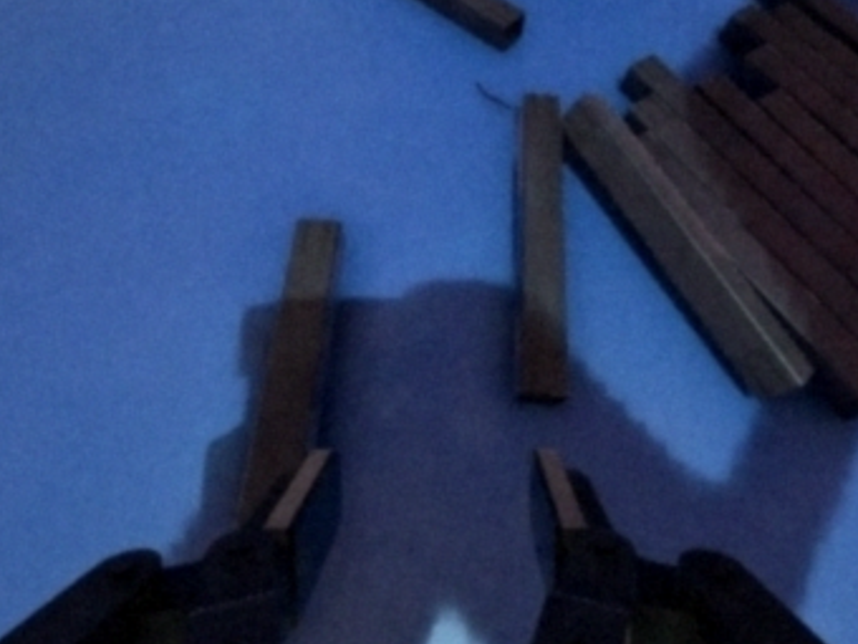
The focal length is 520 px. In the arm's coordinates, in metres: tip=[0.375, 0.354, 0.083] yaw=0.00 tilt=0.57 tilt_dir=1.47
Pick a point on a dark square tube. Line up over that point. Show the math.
Dark square tube: pixel (309, 319)
Going straight down, the gripper lands at: (432, 499)
Error right in the picture ≈ -0.056 m
Error up in the picture ≈ 0.071 m
Picture right, in the arm's axes = (cos(yaw), sin(yaw)) = (cos(0.00), sin(0.00)) = (1.000, 0.000)
Picture up, in the arm's axes = (-sin(yaw), cos(yaw)) = (0.000, 1.000)
Move = error right · picture right + error up · picture up = -0.056 · (1.000, 0.000) + 0.071 · (0.000, 1.000) = (-0.056, 0.071) m
Target = tip + move = (0.375, 0.354) + (-0.056, 0.071) = (0.319, 0.425) m
Length of the move = √((-0.056)² + 0.071²) = 0.090 m
Already lined up (within 0.02 m)? 0.090 ≥ 0.02, so no
